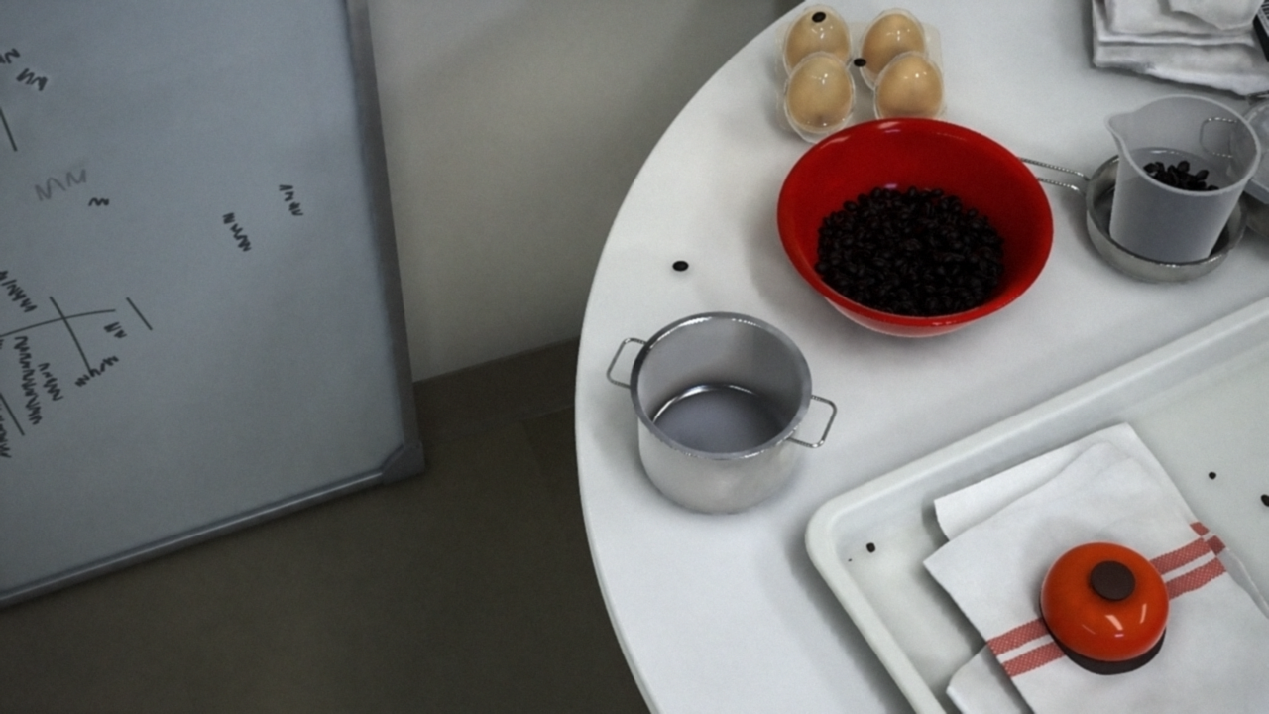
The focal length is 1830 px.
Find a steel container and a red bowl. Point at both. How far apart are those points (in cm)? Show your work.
Steel container: pixel (714, 458), depth ≈ 98.1 cm
Red bowl: pixel (870, 147), depth ≈ 114.4 cm
Gap in the image plane ≈ 21.4 cm
Depth gap = 114.4 − 98.1 = 16.3 cm
Total distance = √(gap in the image plane² + depth gap²) = √(21.4² + 16.3²) = 26.9 cm
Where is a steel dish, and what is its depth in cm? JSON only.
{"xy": [1098, 188], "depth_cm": 116.6}
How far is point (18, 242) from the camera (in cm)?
150.8
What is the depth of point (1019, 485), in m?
1.022
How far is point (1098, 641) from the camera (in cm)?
93.5
